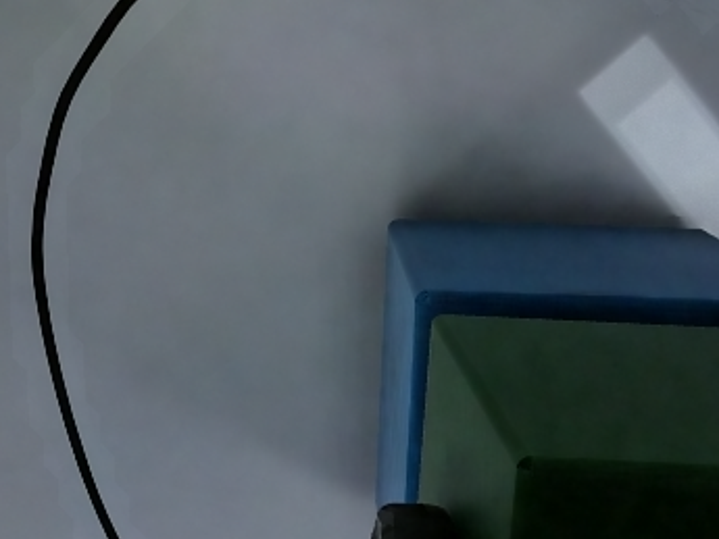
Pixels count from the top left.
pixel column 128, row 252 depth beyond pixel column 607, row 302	46 millimetres
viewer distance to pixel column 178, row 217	187 millimetres
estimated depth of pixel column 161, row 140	185 millimetres
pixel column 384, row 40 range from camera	183 millimetres
